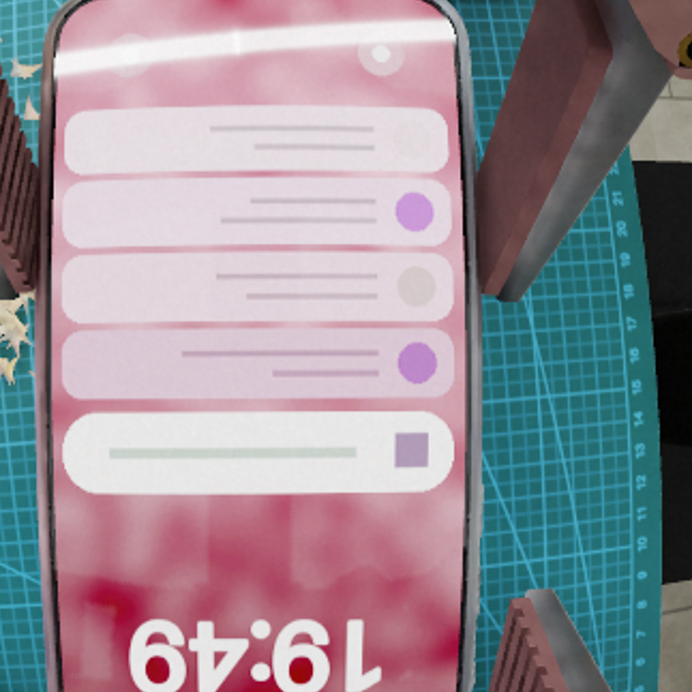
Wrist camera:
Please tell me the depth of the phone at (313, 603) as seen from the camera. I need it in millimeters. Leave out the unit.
132

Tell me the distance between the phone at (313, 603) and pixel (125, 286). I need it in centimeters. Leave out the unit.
6.0

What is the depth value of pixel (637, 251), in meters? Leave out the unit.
0.258

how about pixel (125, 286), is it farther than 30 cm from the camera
No.

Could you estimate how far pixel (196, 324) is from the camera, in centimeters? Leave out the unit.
13.2

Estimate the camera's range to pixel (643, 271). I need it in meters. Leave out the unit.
0.258

